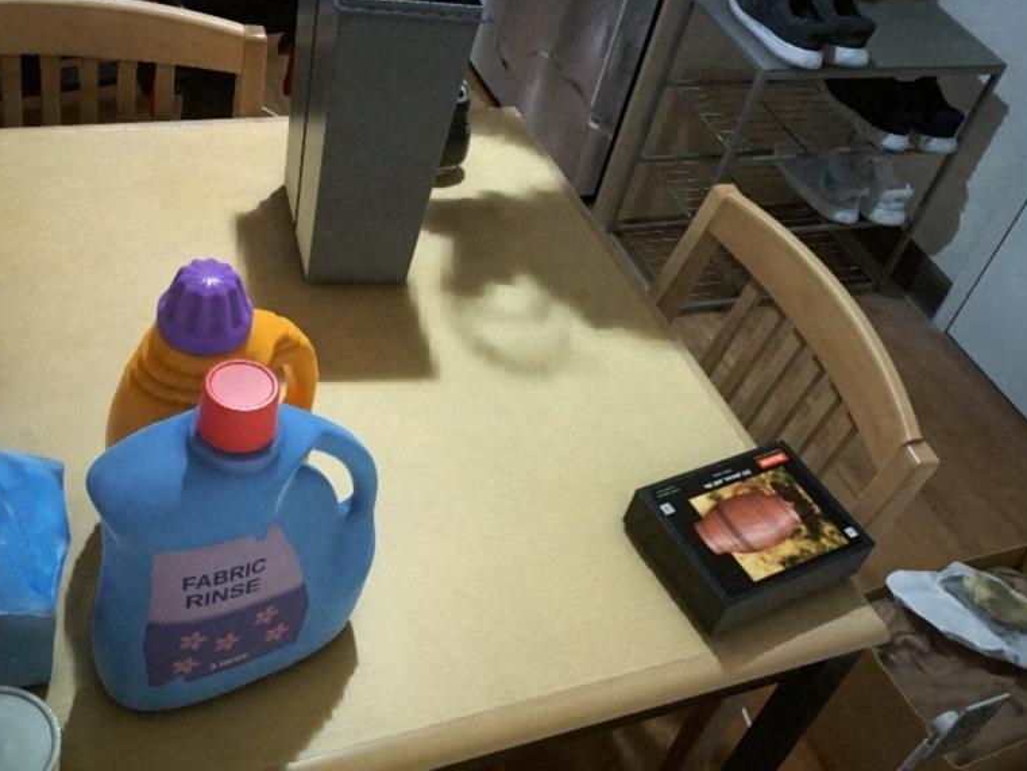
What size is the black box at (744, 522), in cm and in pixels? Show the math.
Real span ≈ 15.2 cm
Edge pixels: (718, 461), (780, 604)
Span in pixels = √((780 − 718)² + (604 − 461)²) = 156 px
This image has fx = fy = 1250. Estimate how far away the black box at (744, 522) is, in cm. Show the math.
Distance = focal length × real span / span in pixels = 1250 × 15.2 / 156 = 121.8 cm
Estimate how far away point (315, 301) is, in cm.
136.5
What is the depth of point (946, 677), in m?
1.91
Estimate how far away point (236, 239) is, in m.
1.41
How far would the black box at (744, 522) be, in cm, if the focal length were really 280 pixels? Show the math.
Distance = focal length × real span / span in pixels = 280 × 15.2 / 156 = 27.3 cm
